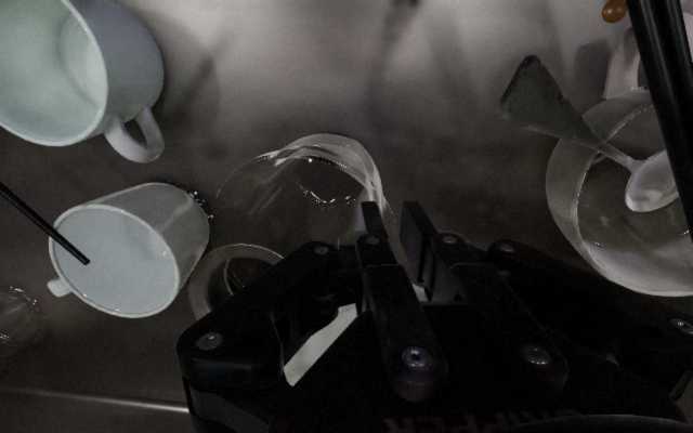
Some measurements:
<question>What is the up/down distance the TCP must travel in the tool frame to align with the white mug at <151, 259>? Reply in plain English.</question>
<answer>That's 5.3 centimeters down, gripper frame.</answer>
<question>which direction should the robot hand go, and how much, to face the spot at pixel <410, 139> straight on
Reply in plain English.</question>
<answer>Slide 3.3 centimeters right and 1.7 centimeters up.</answer>
<question>How far apart sideways are the gripper tips and the utensil at <8, 195>, and in what direction? Reply in plain English.</question>
<answer>Something like 22.4 centimeters left.</answer>
<question>side-to-side offset of the white mug at <151, 259> from fingertips
Reply in plain English.</question>
<answer>Approximately 14.7 centimeters left.</answer>
<question>How far do the fingertips need to slide left or right to match up with the spot at pixel <514, 163>? Reply in plain English.</question>
<answer>Something like 10.6 centimeters right.</answer>
<question>I want to know the distance between the gripper fingertips and the spot at pixel <192, 156>. Reply in plain English.</question>
<answer>Around 18.5 centimeters, I'd say.</answer>
<question>how far forward along the gripper's pointing direction is the white mug at <151, 259> relative to the finger tips
Reply in plain English.</question>
<answer>6.0 centimeters more.</answer>
